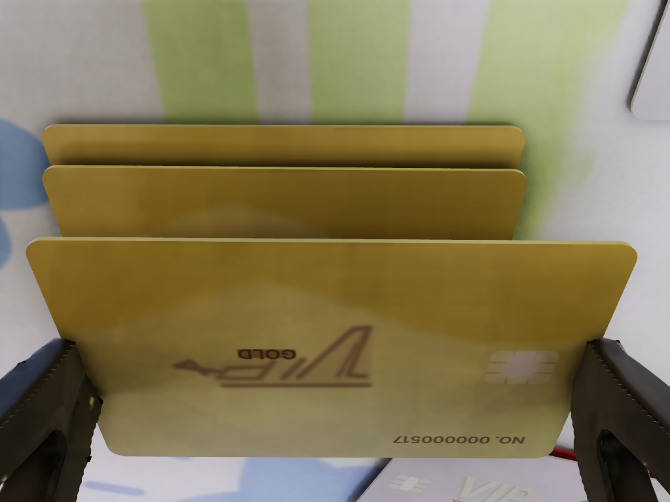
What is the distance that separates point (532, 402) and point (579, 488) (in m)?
0.100

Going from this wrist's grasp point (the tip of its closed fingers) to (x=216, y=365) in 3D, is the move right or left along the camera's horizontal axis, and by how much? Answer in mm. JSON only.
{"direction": "left", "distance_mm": 19}

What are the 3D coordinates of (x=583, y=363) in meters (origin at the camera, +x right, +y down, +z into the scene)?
(0.040, 0.018, 0.096)

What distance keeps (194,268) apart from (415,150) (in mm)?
46

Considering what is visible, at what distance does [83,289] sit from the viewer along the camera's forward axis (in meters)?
0.087

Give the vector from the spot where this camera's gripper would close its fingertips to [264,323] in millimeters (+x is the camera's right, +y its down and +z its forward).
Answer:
(-10, -8, -8)

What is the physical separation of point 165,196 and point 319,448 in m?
0.056

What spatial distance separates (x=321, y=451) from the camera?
115 millimetres

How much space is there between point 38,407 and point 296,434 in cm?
4.6

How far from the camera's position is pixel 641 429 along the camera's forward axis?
0.258ft

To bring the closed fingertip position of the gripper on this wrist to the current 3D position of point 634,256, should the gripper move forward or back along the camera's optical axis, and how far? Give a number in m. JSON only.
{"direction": "back", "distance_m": 0.017}

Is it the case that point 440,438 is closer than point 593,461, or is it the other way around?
point 593,461

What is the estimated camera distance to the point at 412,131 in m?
0.105

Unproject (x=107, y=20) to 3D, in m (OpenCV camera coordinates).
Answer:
(-0.036, -0.036, 0.094)

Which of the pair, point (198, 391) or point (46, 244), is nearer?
point (46, 244)

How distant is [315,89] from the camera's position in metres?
0.102

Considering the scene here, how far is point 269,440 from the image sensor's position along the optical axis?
113 millimetres

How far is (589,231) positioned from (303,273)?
6.9 cm

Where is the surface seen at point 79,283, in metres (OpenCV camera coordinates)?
(-0.037, 0.005, 0.087)

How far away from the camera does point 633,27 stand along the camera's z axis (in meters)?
0.096

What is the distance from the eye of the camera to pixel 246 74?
3.94 inches

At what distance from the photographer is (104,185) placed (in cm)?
10.5

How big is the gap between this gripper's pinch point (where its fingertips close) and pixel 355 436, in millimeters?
20

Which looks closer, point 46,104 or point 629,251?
point 629,251

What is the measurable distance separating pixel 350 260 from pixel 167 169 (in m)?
0.040
